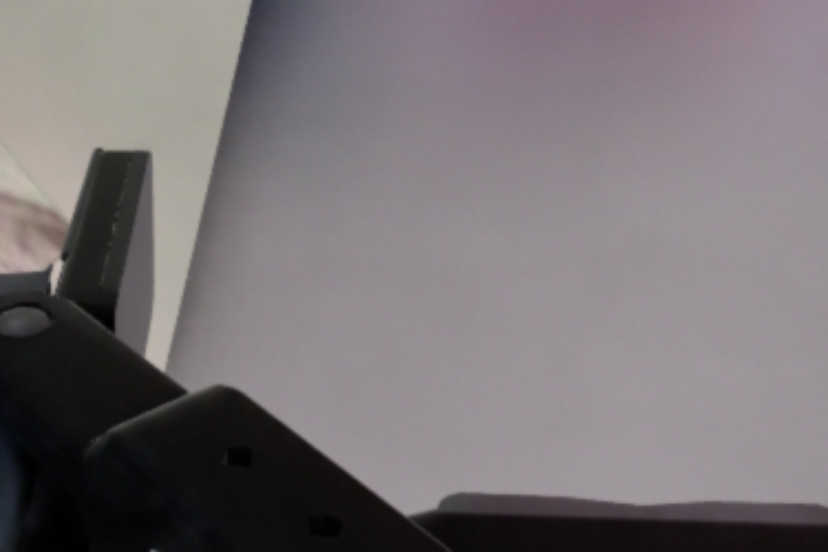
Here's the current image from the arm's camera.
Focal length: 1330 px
Sideways move to line up with point 217,160, please. (Unit: centimetres) Left by 5.5cm
Quick one: lateral offset from the jaws to point 676,175? (Unit: centimetres) Right by 11.2cm
Give the depth of point 676,175 relative to the camera. (Unit: centimetres) 48.7cm
Can you tell how far point 217,160 is from the camera? (Unit: centimetres) 48.3cm
